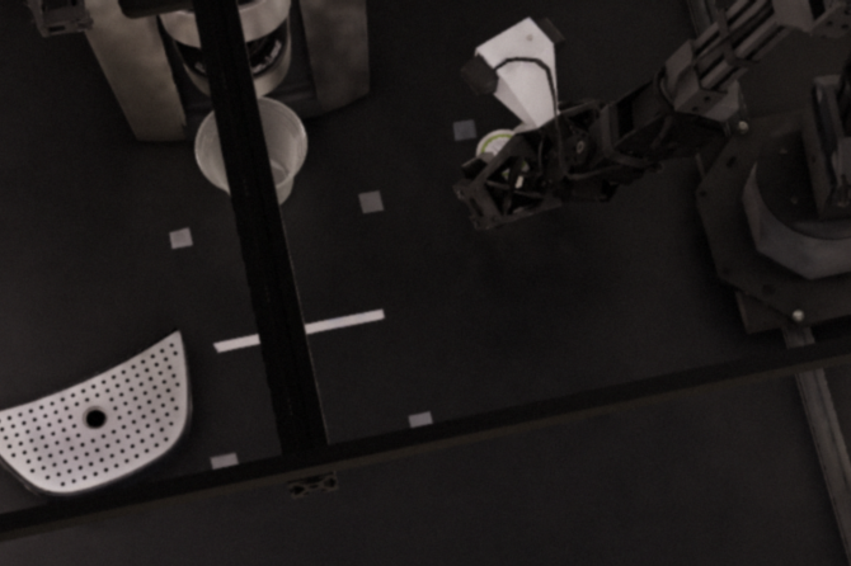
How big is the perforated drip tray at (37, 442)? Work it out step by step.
True size ≈ 15.9 cm
Edge pixels: (8, 464), (187, 387)
Apparent size = sqrt((187 - 8)^2 + (464 - 387)^2) = 195 px
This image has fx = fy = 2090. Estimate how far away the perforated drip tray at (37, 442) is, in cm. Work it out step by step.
Distance = focal length * true size / apparent size = 2090 * 15.9 / 195 = 170.4 cm
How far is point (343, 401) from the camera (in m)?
1.790
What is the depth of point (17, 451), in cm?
172.9
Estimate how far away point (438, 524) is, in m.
1.753
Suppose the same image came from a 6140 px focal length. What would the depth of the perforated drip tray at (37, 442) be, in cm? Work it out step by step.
Distance = focal length * true size / apparent size = 6140 * 15.9 / 195 = 500.6 cm
